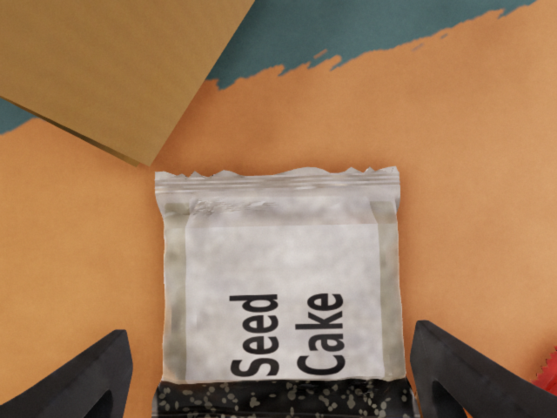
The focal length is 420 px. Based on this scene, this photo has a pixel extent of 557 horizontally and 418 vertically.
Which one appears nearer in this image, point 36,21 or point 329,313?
point 36,21

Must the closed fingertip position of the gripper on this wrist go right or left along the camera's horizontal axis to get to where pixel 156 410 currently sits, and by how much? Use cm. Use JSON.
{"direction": "left", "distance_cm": 3.4}

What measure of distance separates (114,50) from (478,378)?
90mm

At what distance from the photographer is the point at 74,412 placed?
0.267 feet

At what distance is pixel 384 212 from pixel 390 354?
1.61 inches

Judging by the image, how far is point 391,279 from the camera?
0.120 meters

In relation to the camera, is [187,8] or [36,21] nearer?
[36,21]

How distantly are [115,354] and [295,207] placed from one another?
63 mm

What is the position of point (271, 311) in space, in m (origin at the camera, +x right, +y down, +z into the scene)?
(-0.002, 0.029, 0.118)

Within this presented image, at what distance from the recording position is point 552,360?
0.133m

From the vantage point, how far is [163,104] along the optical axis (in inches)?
4.07

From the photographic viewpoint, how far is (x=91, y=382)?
0.088 metres

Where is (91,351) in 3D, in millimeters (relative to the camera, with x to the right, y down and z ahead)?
(-42, 32, 94)

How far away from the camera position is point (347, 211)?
126mm

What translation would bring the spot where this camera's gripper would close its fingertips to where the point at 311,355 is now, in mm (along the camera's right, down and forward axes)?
(11, 4, 4)

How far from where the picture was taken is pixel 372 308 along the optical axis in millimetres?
119

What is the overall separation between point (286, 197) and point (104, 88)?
0.208 feet

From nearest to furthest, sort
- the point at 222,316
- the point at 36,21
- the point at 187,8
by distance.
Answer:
the point at 36,21 → the point at 187,8 → the point at 222,316

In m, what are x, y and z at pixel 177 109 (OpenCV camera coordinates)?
(-0.027, -0.026, 0.112)

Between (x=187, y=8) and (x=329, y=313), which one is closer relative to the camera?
(x=187, y=8)

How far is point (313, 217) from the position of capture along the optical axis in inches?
4.93

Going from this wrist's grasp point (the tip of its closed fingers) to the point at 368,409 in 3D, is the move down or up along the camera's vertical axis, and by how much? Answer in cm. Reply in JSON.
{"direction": "down", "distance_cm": 2.1}

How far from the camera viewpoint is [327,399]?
0.402ft

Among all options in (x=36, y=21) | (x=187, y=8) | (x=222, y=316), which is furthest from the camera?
(x=222, y=316)

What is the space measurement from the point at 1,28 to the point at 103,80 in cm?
2.4

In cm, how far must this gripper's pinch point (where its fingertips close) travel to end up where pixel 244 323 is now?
1.0
